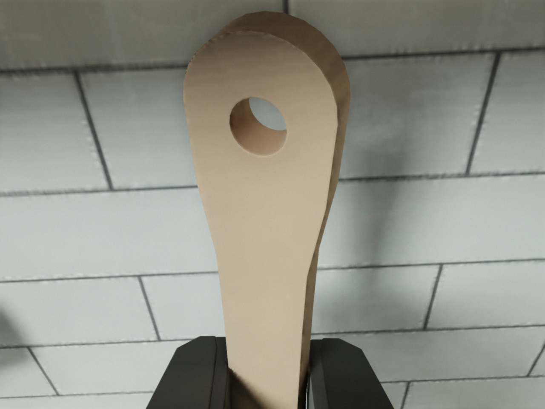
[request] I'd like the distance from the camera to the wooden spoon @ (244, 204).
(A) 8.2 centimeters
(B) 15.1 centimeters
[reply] (A)
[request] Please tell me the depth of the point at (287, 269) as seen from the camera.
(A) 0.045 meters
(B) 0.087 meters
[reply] (B)
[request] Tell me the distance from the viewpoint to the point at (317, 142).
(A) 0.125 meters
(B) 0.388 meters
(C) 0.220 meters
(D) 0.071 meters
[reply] (D)
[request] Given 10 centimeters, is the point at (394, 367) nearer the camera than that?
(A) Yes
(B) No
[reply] (B)
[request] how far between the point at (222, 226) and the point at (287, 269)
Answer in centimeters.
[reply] 1.3 centimeters
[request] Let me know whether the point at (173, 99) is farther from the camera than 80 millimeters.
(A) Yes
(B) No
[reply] (A)
